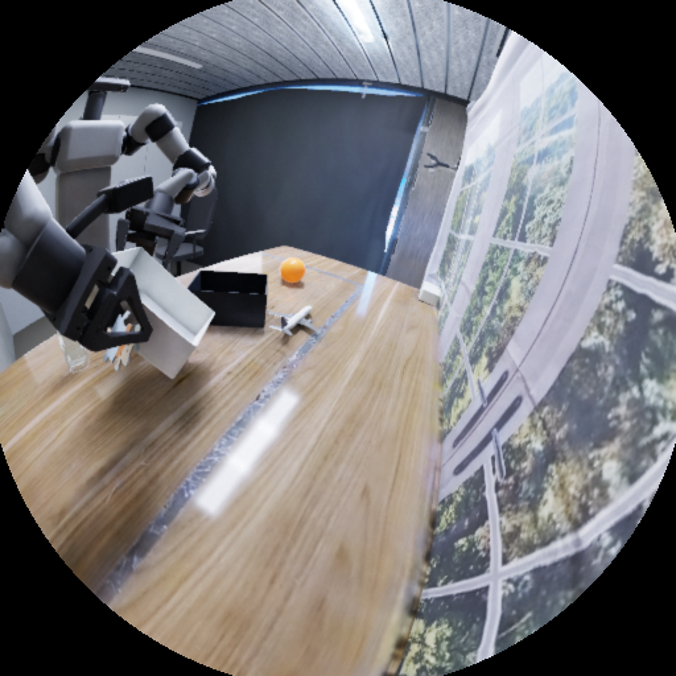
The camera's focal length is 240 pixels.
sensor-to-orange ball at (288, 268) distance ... 657 mm
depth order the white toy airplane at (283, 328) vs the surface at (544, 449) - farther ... the white toy airplane at (283, 328)
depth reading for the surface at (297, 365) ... 406 mm
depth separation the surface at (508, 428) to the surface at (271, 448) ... 89 mm
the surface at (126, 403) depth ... 239 mm
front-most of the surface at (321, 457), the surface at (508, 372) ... the surface at (508, 372)
